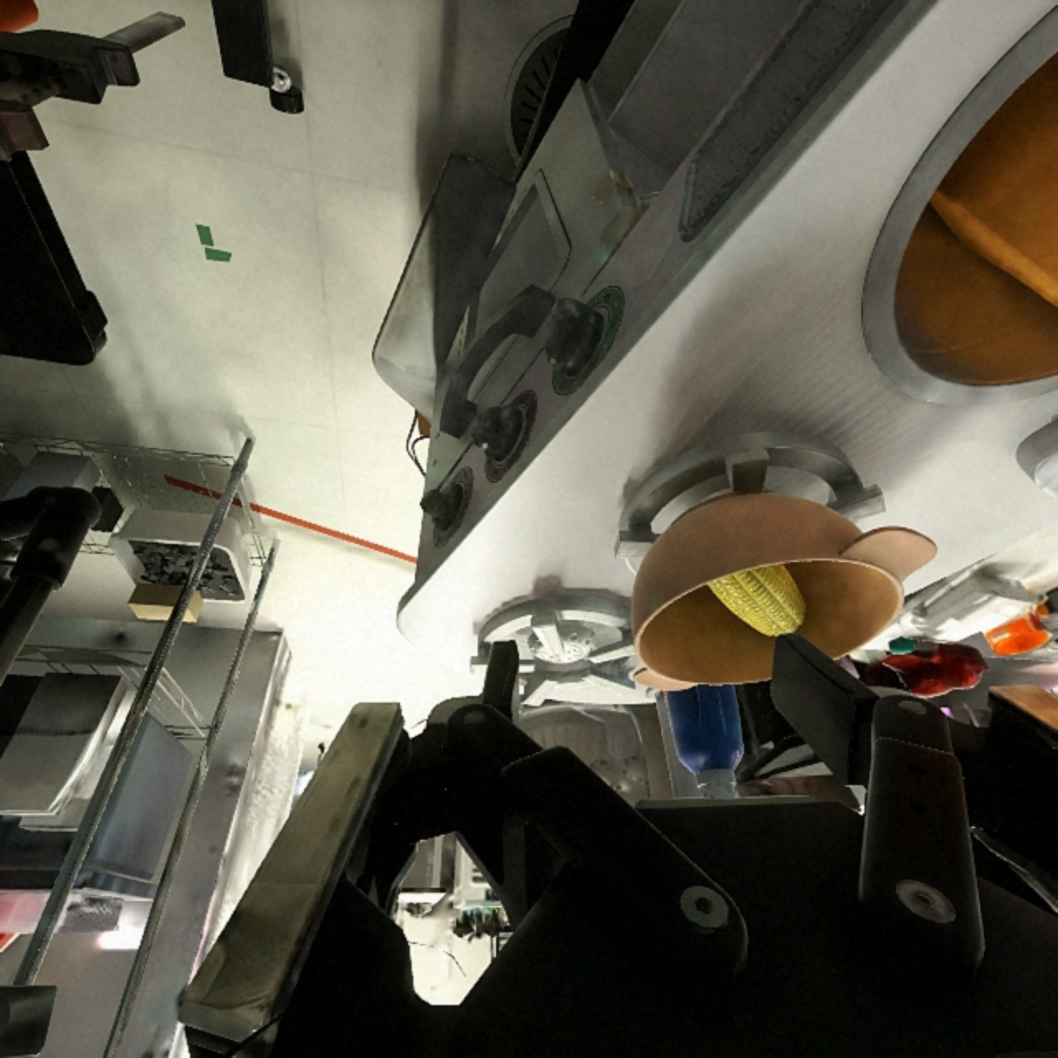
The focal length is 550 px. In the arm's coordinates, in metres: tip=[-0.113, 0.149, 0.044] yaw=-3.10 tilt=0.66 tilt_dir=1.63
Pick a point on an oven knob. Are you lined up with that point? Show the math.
Oven knob: at (571, 323)
Going straight down, the gripper lands at: (594, 390)
Error right in the picture ≈ -0.008 m
Error up in the picture ≈ 0.007 m
Picture right, in the arm's axes = (cos(yaw), sin(yaw)) = (cos(-3.10), sin(-3.10)) = (-0.999, -0.042)
Picture up, in the arm's axes = (-sin(yaw), cos(yaw)) = (0.042, -0.999)
Move = error right · picture right + error up · picture up = -0.008 · (-0.999, -0.042) + 0.007 · (0.042, -0.999) = (0.008, -0.007) m
Goal = tip + move = (-0.113, 0.149) + (0.008, -0.007) = (-0.105, 0.142) m
Distance to move = √(0.008² + (-0.007)²) = 0.011 m
Lined up (within 0.02 m)? 0.011 < 0.02, so yes
